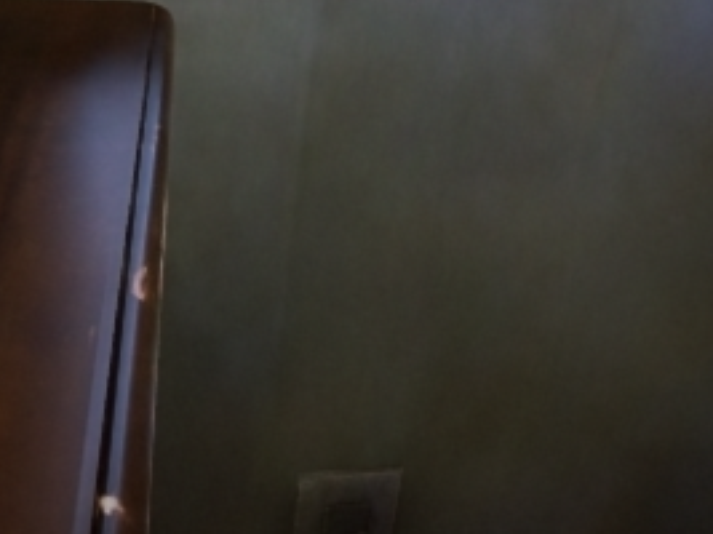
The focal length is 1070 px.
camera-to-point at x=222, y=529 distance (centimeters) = 72.2
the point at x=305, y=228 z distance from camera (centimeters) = 61.0
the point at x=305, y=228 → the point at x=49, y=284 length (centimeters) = 38.9
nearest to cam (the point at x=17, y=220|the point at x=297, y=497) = point at x=17, y=220
